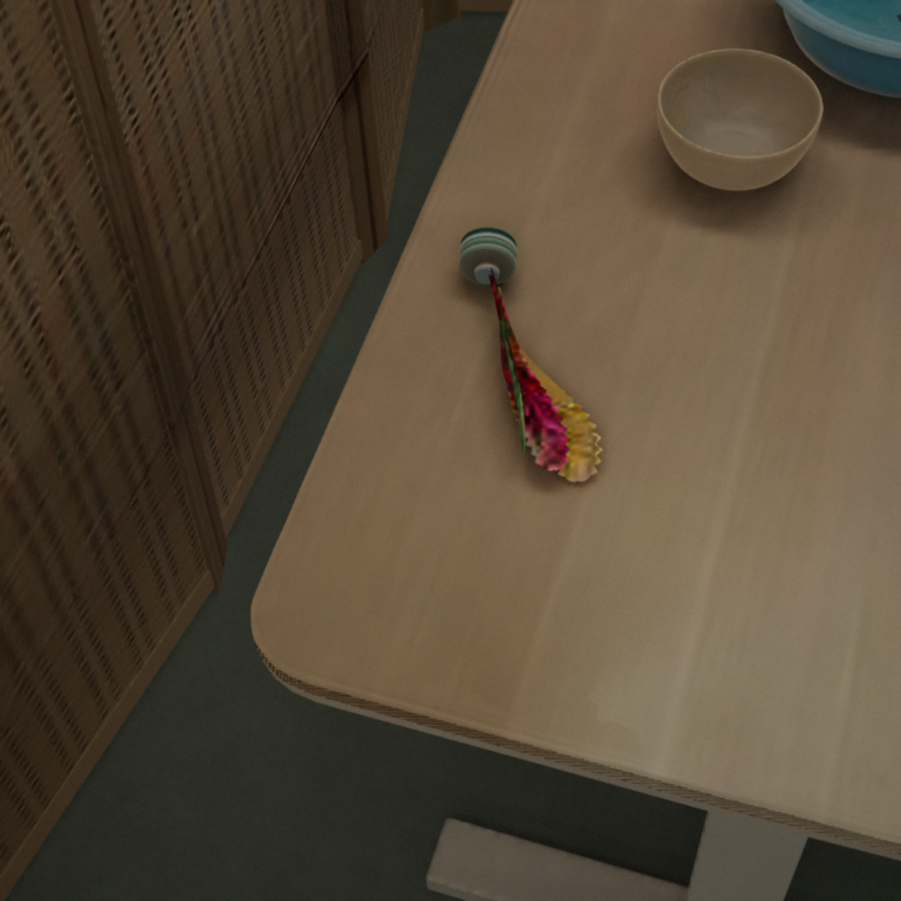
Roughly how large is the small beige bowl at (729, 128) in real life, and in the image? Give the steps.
Real span ~ 11.5 cm
Opposite edges: (658, 119), (821, 119)
Span in pixels = 821 - 658 = 163 px
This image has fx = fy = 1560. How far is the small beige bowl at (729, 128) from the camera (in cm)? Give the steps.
Distance from the camera = focal length * real span / span in pixels = 1560 * 11.5 / 163 = 110.1 cm
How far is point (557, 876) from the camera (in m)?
1.536
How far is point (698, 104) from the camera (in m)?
1.172
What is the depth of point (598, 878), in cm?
153.4
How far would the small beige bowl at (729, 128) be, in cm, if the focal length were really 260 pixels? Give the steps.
Distance from the camera = focal length * real span / span in pixels = 260 * 11.5 / 163 = 18.3 cm
